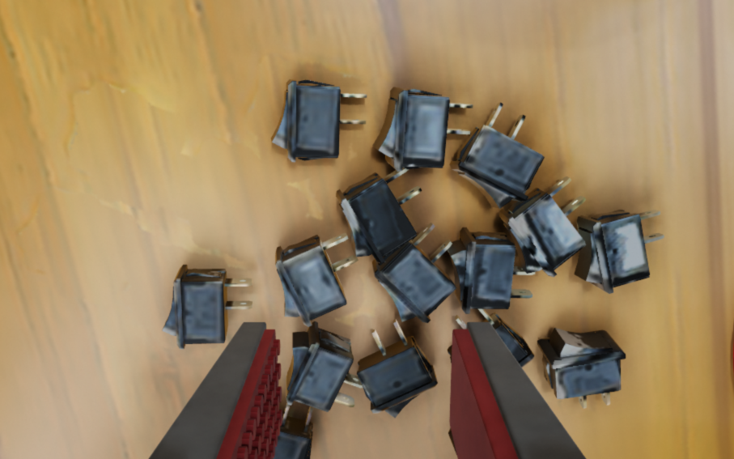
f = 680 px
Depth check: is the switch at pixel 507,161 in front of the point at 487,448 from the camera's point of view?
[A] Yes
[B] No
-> B
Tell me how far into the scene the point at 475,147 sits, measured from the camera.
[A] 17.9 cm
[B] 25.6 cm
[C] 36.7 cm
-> A
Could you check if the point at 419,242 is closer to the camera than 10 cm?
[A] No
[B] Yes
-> A
